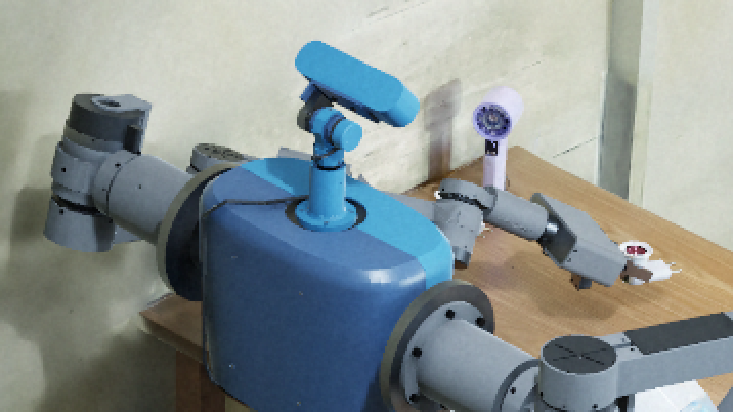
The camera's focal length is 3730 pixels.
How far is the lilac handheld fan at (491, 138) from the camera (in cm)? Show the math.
True span: about 12.8 cm
Edges: (483, 176), (504, 86)
Span in pixels = sqrt((504 - 483)^2 + (176 - 86)^2) = 92 px
Depth = focal length * true span / span in pixels = 3730 * 12.8 / 92 = 519.0 cm
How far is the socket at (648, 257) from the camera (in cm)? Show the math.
True span: about 6.7 cm
Edges: (632, 242), (669, 278)
Span in pixels = sqrt((669 - 632)^2 + (278 - 242)^2) = 52 px
Depth = focal length * true span / span in pixels = 3730 * 6.7 / 52 = 480.6 cm
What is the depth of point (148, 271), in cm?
477.4
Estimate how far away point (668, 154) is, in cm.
552.8
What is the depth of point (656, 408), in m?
4.391
